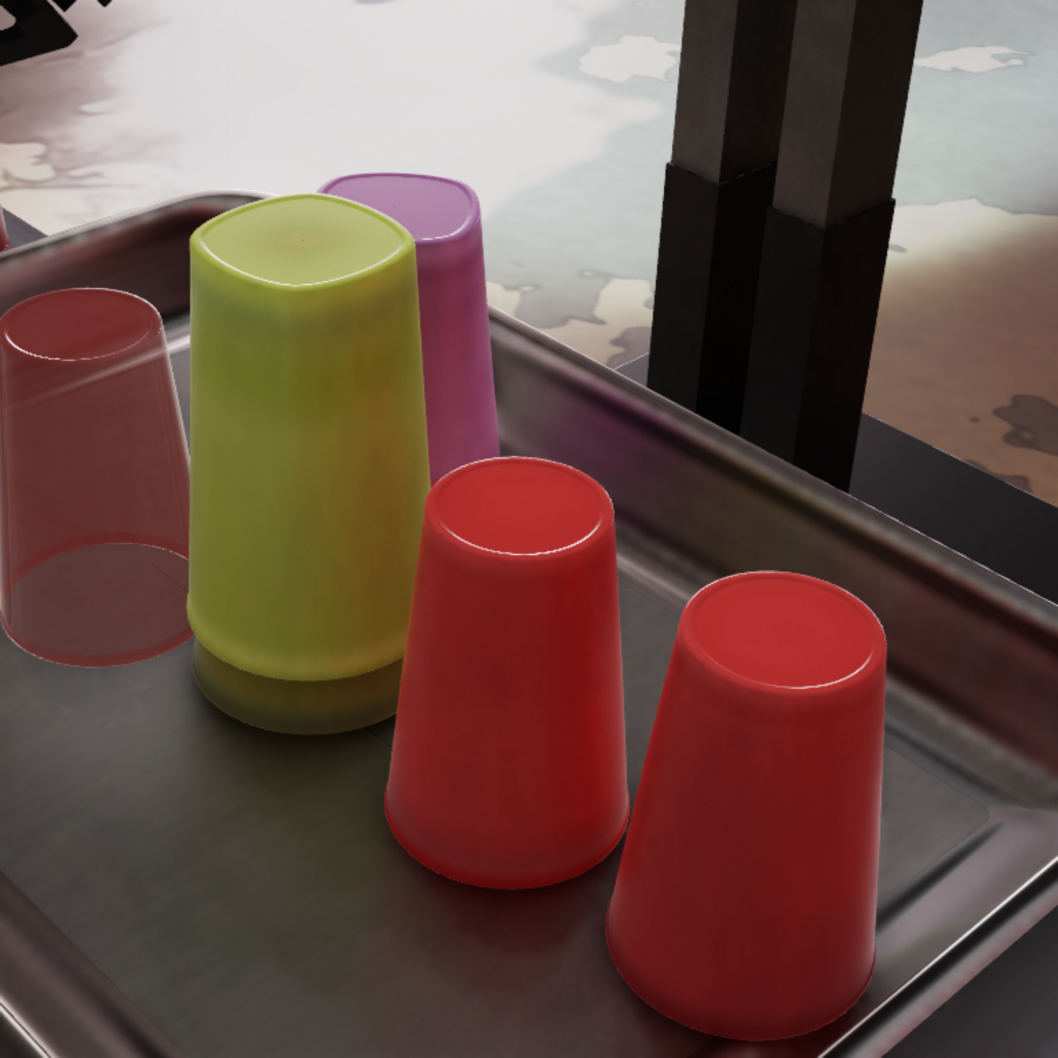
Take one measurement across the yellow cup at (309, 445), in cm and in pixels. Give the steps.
Actual size ≈ 14.6 cm
Edges: (307, 680), (312, 193)
Size in the image = √((312 − 307)² + (680 − 193)²) = 487 px
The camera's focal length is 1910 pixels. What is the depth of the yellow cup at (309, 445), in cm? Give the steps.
Distance from the camera = focal length × actual size / size in the image = 1910 × 14.6 / 487 = 57.3 cm
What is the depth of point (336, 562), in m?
0.563
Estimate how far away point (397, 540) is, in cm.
57.3
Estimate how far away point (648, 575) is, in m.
0.674
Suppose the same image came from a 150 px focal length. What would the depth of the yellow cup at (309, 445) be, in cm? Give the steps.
Distance from the camera = focal length × actual size / size in the image = 150 × 14.6 / 487 = 4.5 cm
